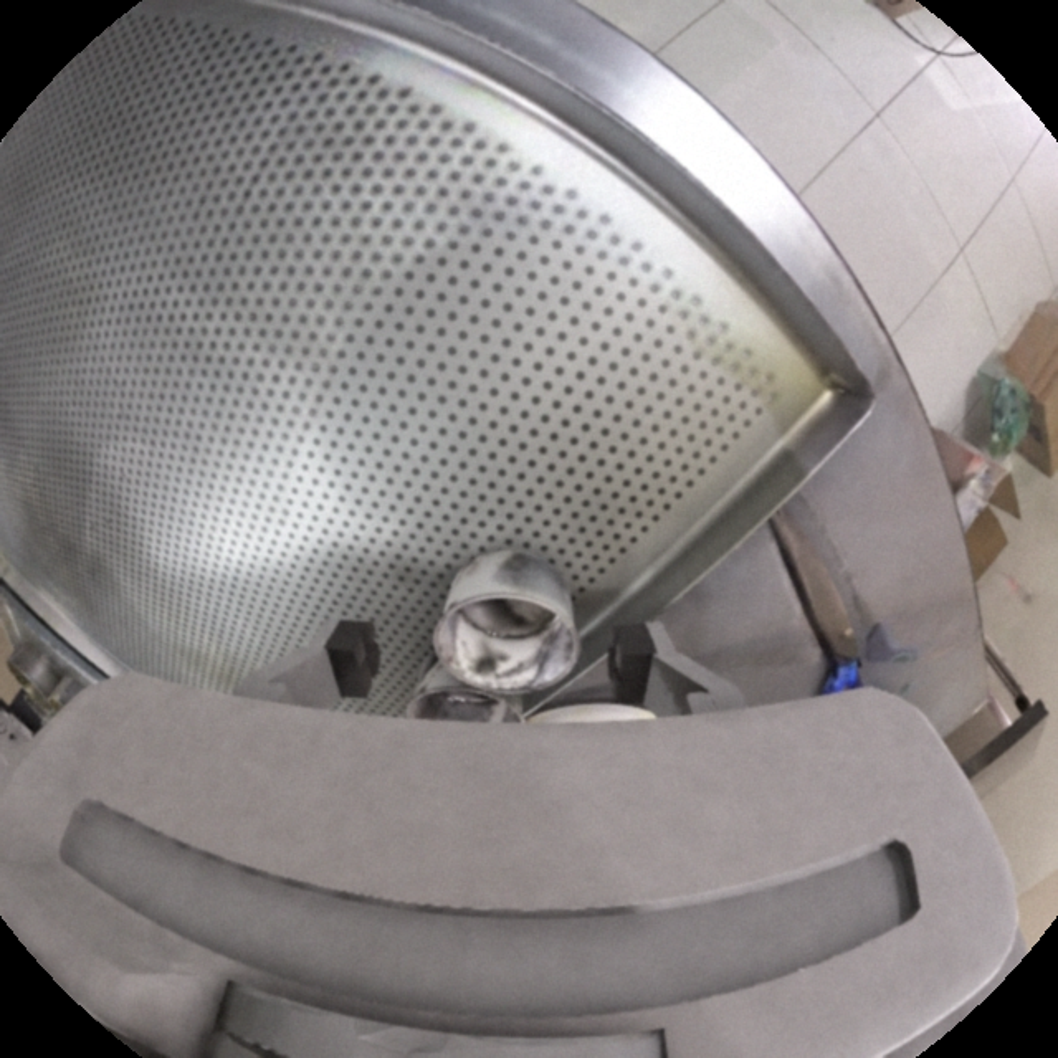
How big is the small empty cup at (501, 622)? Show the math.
Physical size ≈ 3.7 cm
Edge pixels: (438, 622), (573, 622)
Apparent size = 573 - 438 = 135 px
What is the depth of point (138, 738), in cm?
6.0
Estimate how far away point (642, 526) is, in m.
0.132
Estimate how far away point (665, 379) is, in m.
0.108
